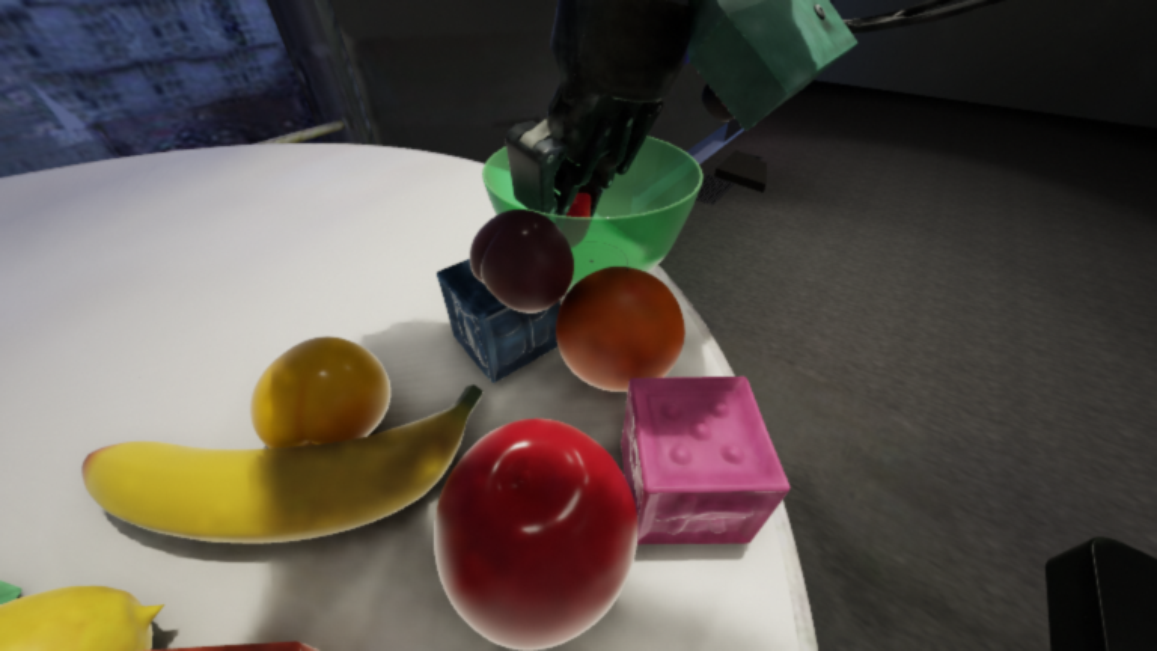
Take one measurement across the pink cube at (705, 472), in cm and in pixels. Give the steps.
Physical size ≈ 7.4 cm
Opposite edges: (705, 376), (705, 544)
Size in the image = 544 − 376 = 168 px
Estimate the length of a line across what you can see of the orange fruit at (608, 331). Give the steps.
Physical size ≈ 6.7 cm
Opposite edges: (560, 352), (677, 303)
Size in the image = √((677 − 560)² + (352 − 303)²) = 127 px
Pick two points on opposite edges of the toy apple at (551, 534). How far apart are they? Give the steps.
Physical size ≈ 6.7 cm
Opposite edges: (433, 534), (637, 534)
Size in the image = 637 − 433 = 204 px
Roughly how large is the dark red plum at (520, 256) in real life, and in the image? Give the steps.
Physical size ≈ 5.2 cm
Opposite edges: (486, 222), (561, 297)
Size in the image = √((561 − 486)² + (297 − 222)²) = 106 px
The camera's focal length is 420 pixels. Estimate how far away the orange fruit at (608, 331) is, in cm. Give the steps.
Depth = focal length × physical size / size in the image = 420 × 6.7 / 127 = 22.2 cm
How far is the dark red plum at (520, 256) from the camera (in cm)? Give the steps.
Depth = focal length × physical size / size in the image = 420 × 5.2 / 106 = 20.6 cm
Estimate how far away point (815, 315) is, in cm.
191.4
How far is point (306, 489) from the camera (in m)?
0.170
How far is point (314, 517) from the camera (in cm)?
17.0
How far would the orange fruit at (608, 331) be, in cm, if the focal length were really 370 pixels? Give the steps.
Depth = focal length × physical size / size in the image = 370 × 6.7 / 127 = 19.5 cm
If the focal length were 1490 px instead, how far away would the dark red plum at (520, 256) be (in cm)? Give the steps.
Depth = focal length × physical size / size in the image = 1490 × 5.2 / 106 = 73.1 cm
